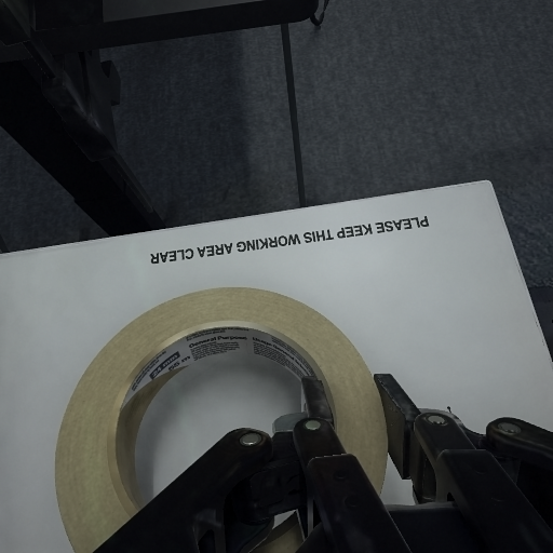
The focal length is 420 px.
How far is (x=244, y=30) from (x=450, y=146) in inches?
27.69

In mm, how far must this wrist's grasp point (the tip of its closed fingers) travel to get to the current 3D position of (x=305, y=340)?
27

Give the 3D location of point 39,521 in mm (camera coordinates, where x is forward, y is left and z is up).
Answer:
(199, 113, -116)

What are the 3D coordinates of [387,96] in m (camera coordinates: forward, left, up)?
(1.147, -0.303, 0.492)

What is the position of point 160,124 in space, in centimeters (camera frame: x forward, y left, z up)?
(117.7, 32.6, 42.6)

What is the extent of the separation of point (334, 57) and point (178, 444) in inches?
48.99

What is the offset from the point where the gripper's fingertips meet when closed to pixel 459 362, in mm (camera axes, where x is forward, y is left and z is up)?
(41, -64, 6)

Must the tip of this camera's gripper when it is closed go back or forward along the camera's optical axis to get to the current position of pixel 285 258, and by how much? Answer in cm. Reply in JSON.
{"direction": "forward", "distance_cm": 6.5}

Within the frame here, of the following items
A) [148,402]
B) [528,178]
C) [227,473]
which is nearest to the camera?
[227,473]

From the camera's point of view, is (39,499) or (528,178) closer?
(39,499)

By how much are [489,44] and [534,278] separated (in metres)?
0.697

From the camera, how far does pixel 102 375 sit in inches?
6.30

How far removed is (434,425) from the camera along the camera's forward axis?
4.70 inches

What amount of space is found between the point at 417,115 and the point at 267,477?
118.3 centimetres

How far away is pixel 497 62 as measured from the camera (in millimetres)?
1156

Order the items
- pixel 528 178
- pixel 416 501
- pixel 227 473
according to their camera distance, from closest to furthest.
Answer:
pixel 227 473, pixel 416 501, pixel 528 178

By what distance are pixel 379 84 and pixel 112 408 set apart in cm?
121.4

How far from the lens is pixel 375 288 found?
0.730 ft

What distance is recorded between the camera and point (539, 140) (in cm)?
106.8

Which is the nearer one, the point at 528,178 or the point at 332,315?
the point at 332,315

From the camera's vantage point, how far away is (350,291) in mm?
223

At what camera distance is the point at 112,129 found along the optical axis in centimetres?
35.0

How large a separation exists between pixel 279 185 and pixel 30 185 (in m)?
0.681

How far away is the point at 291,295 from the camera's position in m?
0.225

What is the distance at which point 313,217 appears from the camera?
9.40 inches

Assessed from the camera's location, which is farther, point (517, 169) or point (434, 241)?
point (517, 169)

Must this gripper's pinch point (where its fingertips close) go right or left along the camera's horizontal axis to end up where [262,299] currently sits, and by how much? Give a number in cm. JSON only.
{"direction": "left", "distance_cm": 3.3}
